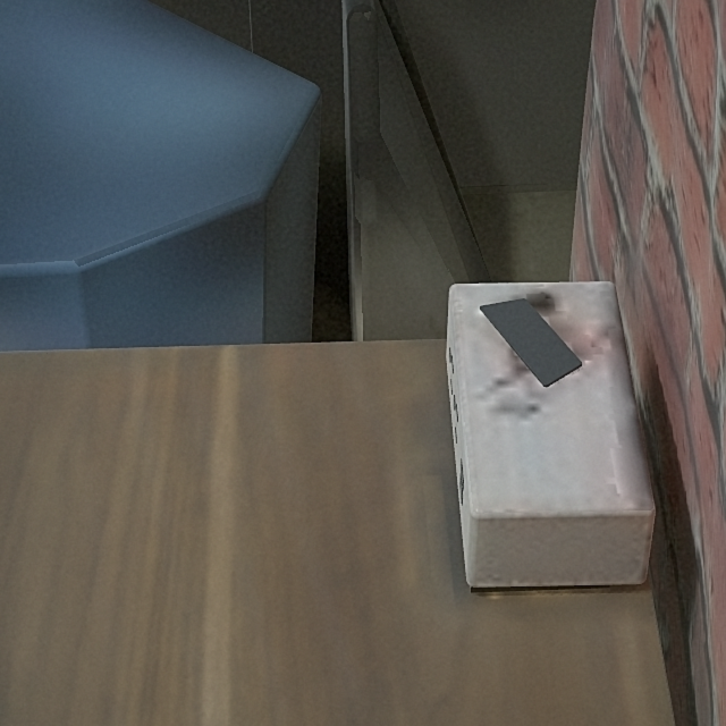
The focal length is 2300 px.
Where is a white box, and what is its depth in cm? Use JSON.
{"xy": [577, 469], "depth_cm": 90.0}
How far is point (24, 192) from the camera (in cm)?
192.0
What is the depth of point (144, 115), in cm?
199.8
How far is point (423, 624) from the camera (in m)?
0.903
